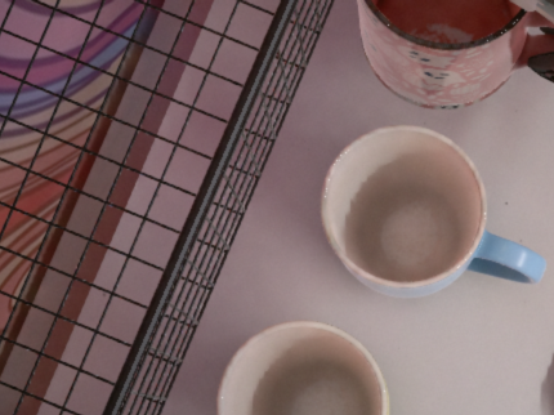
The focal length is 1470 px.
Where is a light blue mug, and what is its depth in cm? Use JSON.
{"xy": [416, 240], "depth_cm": 82.3}
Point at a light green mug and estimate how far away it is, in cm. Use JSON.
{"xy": [313, 395], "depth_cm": 81.1}
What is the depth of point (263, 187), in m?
0.833
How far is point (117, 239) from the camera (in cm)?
82.7
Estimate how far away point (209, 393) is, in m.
0.817
